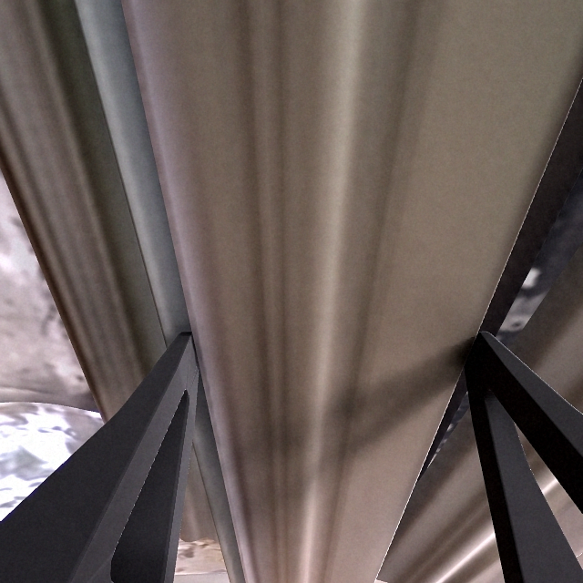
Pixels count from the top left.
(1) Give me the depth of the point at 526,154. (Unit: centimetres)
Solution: 8.5 cm
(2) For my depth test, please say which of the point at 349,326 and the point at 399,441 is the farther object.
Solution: the point at 399,441
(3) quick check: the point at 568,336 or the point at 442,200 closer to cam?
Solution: the point at 442,200
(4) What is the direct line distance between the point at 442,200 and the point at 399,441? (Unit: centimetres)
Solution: 9.4 cm
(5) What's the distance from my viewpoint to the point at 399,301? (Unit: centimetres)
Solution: 10.8 cm
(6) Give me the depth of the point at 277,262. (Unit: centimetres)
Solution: 9.9 cm
